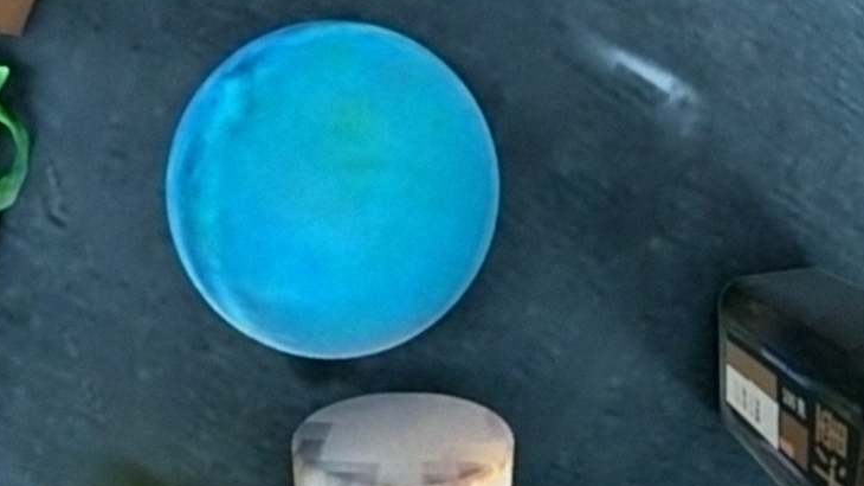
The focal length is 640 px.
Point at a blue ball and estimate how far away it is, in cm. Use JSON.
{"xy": [384, 162], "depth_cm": 9.3}
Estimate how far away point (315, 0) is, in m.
0.141
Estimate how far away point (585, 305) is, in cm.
16.1
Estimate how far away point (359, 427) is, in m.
0.122
